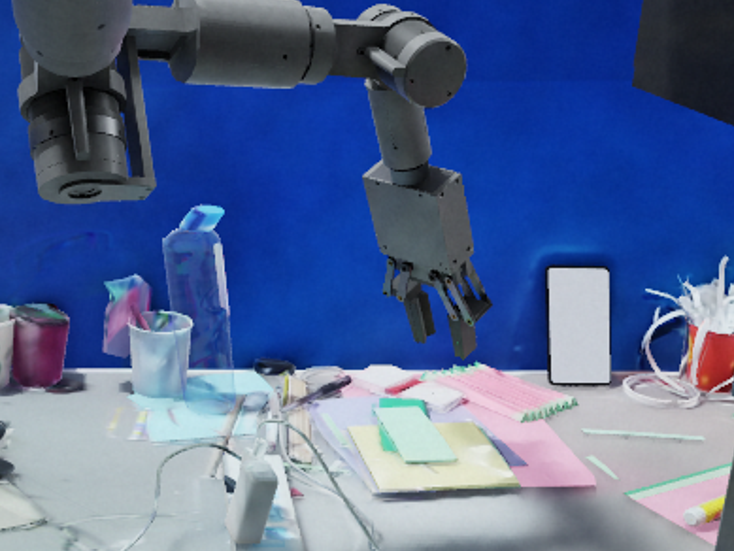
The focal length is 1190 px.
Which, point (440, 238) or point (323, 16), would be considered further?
point (440, 238)

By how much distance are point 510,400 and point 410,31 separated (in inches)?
21.00

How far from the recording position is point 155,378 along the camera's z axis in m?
1.32

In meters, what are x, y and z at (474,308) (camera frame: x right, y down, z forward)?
(0.107, 0.033, 1.196)

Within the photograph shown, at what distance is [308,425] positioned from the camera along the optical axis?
4.201 ft

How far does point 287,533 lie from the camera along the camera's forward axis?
3.309 ft

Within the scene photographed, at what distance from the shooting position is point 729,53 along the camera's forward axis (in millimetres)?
552

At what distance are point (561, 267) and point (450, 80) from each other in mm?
522

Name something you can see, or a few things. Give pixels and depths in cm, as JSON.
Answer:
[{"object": "pink paper sheet", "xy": [553, 465], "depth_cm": 124.0}, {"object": "light blue paper sheet", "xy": [170, 421], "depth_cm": 126.8}, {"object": "red cup", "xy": [708, 367], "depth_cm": 147.1}]

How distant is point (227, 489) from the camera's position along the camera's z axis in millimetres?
1068

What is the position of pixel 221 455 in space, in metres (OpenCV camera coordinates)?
(-0.147, 0.183, 1.192)

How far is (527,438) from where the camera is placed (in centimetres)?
129.9

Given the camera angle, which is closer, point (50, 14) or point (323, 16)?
point (50, 14)

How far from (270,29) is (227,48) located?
39 mm

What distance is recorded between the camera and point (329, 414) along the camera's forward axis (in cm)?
131.5

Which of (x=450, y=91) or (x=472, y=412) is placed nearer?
(x=450, y=91)

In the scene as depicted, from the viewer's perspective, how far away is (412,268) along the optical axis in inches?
47.69

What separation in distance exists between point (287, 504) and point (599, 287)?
0.58 m
